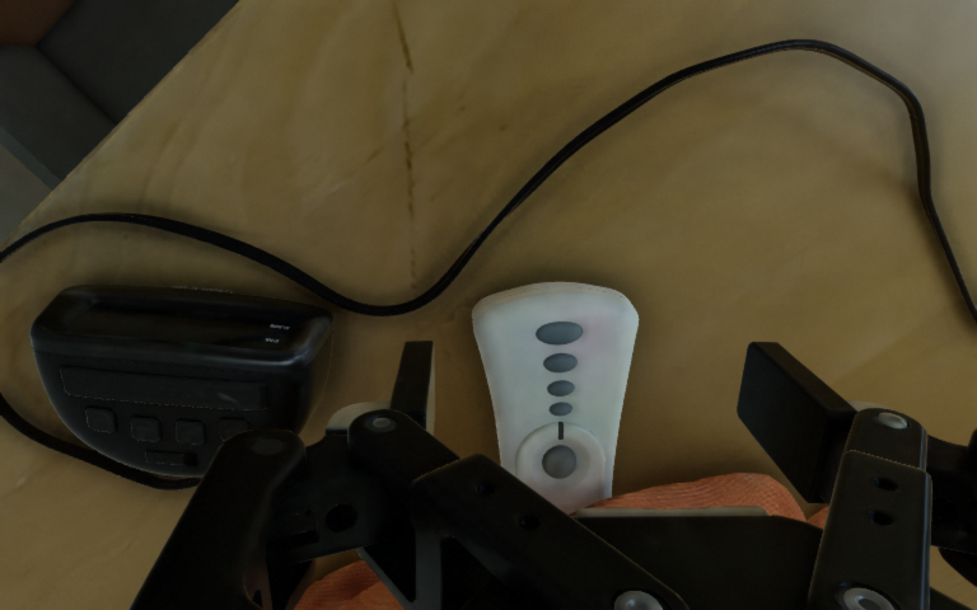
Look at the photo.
The end effector reaches the black alarm clock at x=243, y=366 with its fingertips after moving 10.6 cm to the left, 2.2 cm down and 4.7 cm forward.
The end effector reaches the spot at pixel x=330, y=573 with its fingertips after moving 9.5 cm to the left, 14.6 cm down and 8.3 cm forward.
The end effector reaches the spot at pixel x=113, y=370 with its fingertips after moving 15.0 cm to the left, 2.3 cm down and 4.7 cm forward.
Distance from the fingertips to the black power cord at x=443, y=285: 8.9 cm.
Along where the gripper points, the separation between its tips and the spot at pixel x=279, y=275 is 8.9 cm.
The left/right gap between the gripper fingers and the spot at pixel x=279, y=275 measures 10.3 cm to the left.
